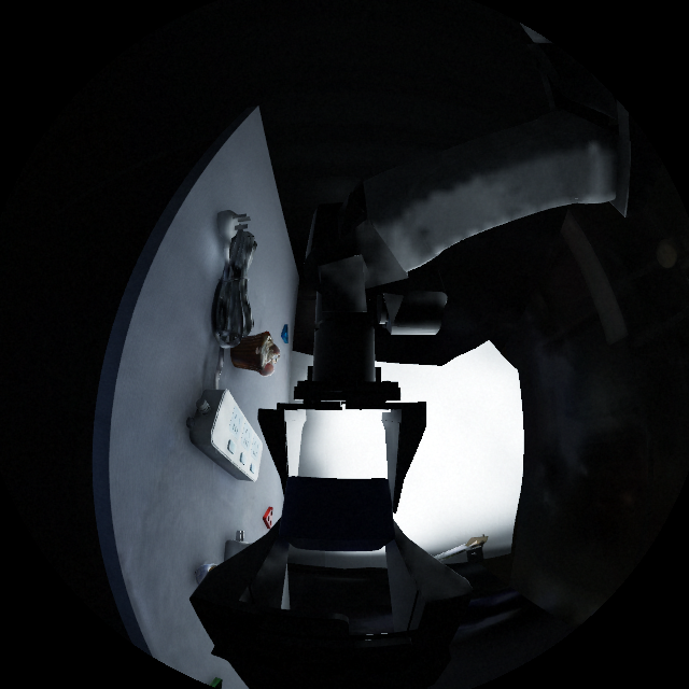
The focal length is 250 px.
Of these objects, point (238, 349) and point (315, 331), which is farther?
point (238, 349)

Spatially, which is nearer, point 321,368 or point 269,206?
point 321,368

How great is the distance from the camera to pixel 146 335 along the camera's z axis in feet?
0.55

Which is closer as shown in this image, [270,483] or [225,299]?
[225,299]

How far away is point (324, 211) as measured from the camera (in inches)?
7.40

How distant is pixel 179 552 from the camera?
0.15 m

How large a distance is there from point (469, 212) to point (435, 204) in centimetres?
2.5

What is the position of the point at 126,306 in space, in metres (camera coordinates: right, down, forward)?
(-0.179, -0.031, 0.152)

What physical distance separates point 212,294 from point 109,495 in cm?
25.1

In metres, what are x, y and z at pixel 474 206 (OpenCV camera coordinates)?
(0.080, -0.085, 0.125)

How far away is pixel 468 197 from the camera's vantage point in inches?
4.75

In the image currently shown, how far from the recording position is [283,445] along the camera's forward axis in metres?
0.17

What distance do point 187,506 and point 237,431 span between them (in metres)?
0.12

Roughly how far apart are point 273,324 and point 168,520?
1.528ft

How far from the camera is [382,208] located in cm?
13.0

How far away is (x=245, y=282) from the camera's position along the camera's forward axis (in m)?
0.32

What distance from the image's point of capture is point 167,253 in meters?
0.19

